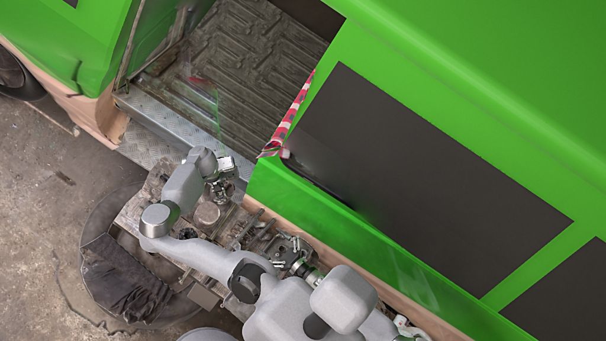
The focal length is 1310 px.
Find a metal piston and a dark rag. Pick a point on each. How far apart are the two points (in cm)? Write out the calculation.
Metal piston: pixel (204, 218), depth ≈ 430.8 cm
Dark rag: pixel (120, 274), depth ≈ 460.3 cm
Difference in the image plane ≈ 38.1 cm
Depth difference = 460.3 - 430.8 = 29.5 cm
Straight-line distance = sqrt(difference in the image plane^2 + depth difference^2) = sqrt(38.1^2 + 29.5^2) = 48.2 cm
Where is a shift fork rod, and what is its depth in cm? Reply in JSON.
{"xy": [235, 245], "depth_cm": 431.3}
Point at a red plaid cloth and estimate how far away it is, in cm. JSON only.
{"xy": [280, 129], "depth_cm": 388.3}
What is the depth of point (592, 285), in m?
3.746
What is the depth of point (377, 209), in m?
3.998
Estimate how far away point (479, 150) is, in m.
3.552
